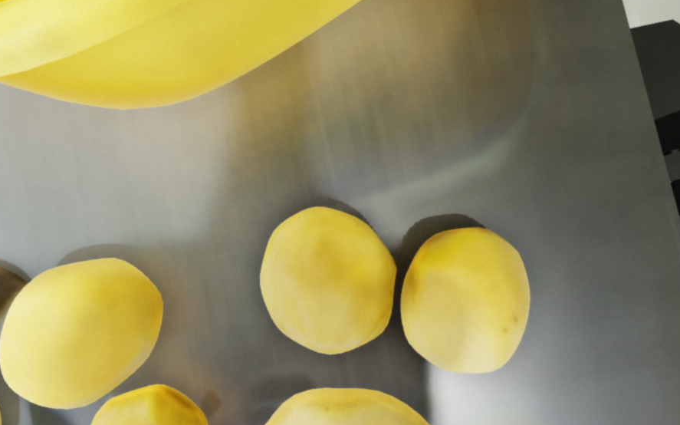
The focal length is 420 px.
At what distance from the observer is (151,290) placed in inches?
5.42

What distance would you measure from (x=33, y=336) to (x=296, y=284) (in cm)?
7.2

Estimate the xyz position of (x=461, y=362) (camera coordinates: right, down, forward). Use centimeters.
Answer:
(3.7, 4.6, 12.7)

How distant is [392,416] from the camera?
3.15 inches

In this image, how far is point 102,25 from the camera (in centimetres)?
6.1

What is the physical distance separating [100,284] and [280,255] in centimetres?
5.5

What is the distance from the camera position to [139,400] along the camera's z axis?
0.13 meters

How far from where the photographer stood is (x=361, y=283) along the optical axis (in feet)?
0.39

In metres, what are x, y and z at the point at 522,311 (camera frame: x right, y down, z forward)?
(0.055, 0.030, 0.126)

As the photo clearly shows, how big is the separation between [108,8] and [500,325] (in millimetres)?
116

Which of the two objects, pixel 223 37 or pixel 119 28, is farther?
pixel 223 37

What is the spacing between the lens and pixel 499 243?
5.10 inches

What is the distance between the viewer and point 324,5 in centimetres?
10.5

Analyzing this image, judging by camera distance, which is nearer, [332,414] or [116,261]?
[332,414]

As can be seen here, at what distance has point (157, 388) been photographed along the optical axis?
136mm

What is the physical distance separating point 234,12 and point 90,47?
0.03 metres

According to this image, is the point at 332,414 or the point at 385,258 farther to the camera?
the point at 385,258

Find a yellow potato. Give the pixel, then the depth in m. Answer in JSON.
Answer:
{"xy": [108, 338], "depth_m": 0.122}
